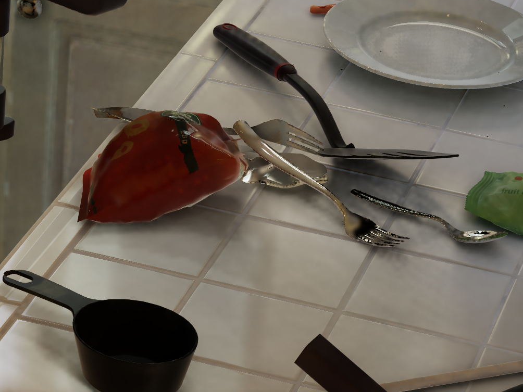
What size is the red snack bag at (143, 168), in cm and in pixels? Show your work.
Real size ~ 13.2 cm
Endpoints: (82, 191), (232, 136)
Apparent size = sqrt((232 - 82)**2 + (191 - 136)**2) = 160 px
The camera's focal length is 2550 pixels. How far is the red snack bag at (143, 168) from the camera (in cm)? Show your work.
Distance from the camera = focal length * real size / apparent size = 2550 * 13.2 / 160 = 210.4 cm
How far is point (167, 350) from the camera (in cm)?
182.5
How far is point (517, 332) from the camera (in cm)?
191.8
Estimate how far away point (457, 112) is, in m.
2.244
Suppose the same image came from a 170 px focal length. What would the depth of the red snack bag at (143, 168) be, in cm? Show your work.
Distance from the camera = focal length * real size / apparent size = 170 * 13.2 / 160 = 14.0 cm
